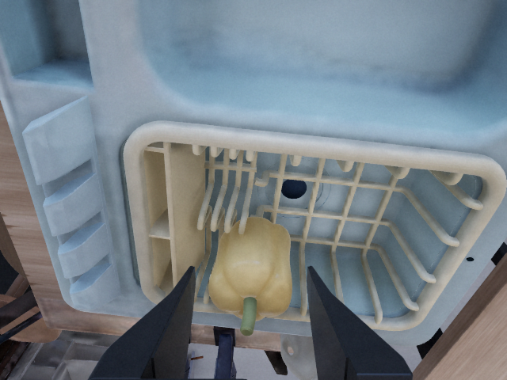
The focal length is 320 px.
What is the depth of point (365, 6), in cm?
16.5
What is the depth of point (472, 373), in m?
0.43
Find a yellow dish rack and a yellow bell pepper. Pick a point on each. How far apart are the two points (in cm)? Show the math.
Yellow dish rack: at (172, 210), depth ≈ 16.8 cm
Yellow bell pepper: at (264, 265), depth ≈ 16.9 cm
Offset in the image plane ≈ 5.7 cm
Depth offset = 16.9 - 16.8 = 0.1 cm
Distance = √(offset in the image plane² + depth offset²) = √(5.7² + 0.1²) = 5.7 cm
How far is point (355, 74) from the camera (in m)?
0.18
